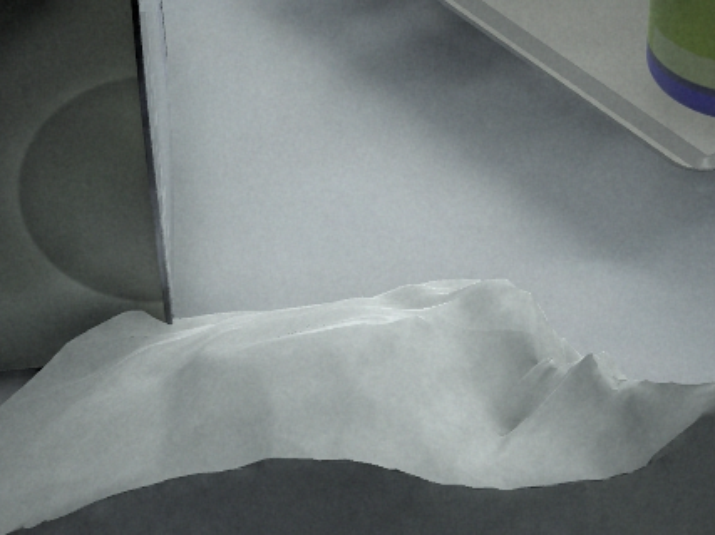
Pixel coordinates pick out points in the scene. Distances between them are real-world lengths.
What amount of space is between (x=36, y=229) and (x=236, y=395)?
3.62 inches

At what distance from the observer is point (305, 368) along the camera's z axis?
0.535 metres

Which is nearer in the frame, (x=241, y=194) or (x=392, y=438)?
(x=392, y=438)

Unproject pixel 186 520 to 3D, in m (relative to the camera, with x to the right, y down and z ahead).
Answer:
(-0.029, 0.043, 0.544)

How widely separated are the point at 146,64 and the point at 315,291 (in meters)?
0.066

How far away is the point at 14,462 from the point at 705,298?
155 millimetres

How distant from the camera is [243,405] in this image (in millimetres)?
536

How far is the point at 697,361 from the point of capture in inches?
24.72

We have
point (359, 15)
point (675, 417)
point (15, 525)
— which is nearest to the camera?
point (675, 417)

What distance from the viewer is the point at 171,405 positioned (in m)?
0.554

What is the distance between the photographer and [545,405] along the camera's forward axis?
0.526 metres

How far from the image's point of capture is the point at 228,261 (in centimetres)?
66.3

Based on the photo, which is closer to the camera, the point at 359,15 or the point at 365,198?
the point at 365,198

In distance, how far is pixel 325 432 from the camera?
527 mm

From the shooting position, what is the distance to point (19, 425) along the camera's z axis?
1.922 ft

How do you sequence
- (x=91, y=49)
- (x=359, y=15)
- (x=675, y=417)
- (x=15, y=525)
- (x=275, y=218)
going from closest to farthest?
(x=675, y=417), (x=15, y=525), (x=91, y=49), (x=275, y=218), (x=359, y=15)

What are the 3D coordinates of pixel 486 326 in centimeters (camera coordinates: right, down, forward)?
(2.2, 1.0, 54.3)

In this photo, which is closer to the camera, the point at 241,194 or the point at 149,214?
the point at 149,214

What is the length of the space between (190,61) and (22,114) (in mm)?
129

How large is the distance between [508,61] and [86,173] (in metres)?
0.142

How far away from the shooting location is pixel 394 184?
0.682m

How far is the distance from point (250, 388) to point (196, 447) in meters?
0.013

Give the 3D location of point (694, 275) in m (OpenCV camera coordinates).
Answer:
(0.069, 0.002, 0.651)
